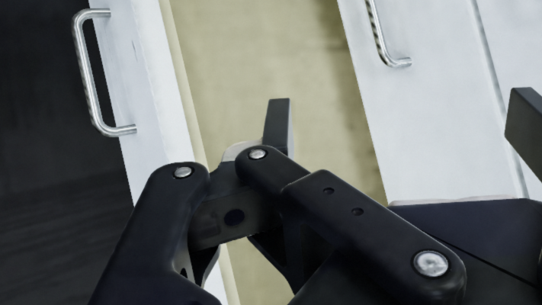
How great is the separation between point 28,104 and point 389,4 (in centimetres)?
65.6

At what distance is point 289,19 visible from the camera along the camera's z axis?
52.1 cm

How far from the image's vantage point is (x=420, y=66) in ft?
1.102

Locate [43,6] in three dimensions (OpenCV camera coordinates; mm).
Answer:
(-388, -257, 800)

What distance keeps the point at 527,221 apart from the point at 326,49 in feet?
1.573

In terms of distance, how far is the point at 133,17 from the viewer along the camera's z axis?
1.078ft

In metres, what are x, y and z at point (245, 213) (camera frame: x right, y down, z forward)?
(-0.006, 0.016, 0.119)

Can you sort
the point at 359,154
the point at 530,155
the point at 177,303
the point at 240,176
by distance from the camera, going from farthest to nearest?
the point at 359,154 > the point at 530,155 > the point at 240,176 > the point at 177,303

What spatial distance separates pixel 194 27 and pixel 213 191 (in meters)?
0.383

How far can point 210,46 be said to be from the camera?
47.1 centimetres

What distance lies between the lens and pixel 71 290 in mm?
789

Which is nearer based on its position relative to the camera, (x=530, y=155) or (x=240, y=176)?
(x=240, y=176)

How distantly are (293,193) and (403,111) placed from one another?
0.295m

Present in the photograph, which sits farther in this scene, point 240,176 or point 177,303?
point 240,176

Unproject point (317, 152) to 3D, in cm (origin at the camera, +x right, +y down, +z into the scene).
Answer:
(5.8, -0.1, 52.2)

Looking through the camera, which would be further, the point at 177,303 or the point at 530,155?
the point at 530,155

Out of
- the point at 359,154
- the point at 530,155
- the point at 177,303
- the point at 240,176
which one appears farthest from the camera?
the point at 359,154

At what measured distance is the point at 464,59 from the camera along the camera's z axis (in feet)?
0.977

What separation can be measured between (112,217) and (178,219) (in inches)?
30.41

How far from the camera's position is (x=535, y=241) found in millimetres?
82

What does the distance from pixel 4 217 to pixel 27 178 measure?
65 millimetres

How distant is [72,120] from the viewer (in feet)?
2.646

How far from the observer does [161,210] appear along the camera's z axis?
102mm
